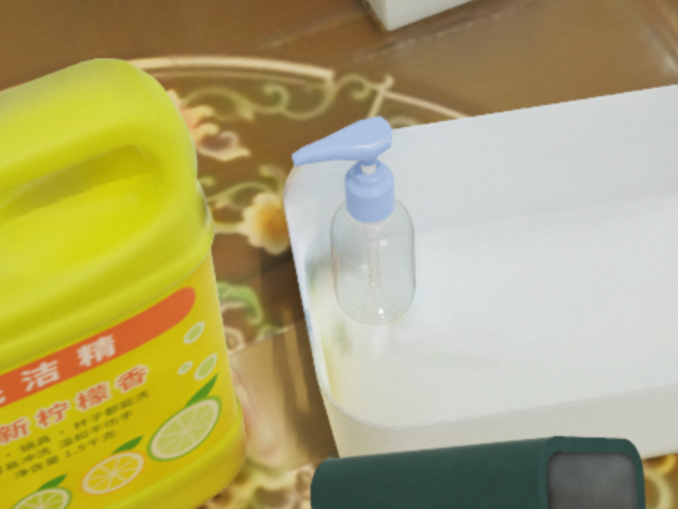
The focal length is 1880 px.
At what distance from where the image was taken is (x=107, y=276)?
0.614 meters

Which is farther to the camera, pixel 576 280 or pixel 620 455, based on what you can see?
pixel 576 280

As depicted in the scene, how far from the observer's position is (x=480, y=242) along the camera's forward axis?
830mm

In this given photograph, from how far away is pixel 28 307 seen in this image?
60.7 cm

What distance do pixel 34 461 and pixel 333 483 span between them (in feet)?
0.718

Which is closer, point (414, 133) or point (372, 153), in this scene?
point (372, 153)

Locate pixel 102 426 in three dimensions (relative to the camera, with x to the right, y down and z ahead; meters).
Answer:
(-0.085, 0.062, 0.672)

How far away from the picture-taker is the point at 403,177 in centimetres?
80.3

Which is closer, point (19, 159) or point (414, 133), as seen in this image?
point (19, 159)

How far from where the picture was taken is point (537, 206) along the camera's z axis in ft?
2.723

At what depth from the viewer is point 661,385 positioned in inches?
27.65

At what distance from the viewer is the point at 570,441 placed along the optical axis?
1.467ft

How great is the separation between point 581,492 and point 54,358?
0.783 feet

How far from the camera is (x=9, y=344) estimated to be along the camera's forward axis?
613mm

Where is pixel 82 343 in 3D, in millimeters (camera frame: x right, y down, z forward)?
(-86, 30, 631)

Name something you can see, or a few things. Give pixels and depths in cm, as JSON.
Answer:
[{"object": "clear pump bottle", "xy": [388, 279], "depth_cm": 77.8}]

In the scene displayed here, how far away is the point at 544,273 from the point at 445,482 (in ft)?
1.223

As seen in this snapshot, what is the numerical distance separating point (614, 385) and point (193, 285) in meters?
0.218
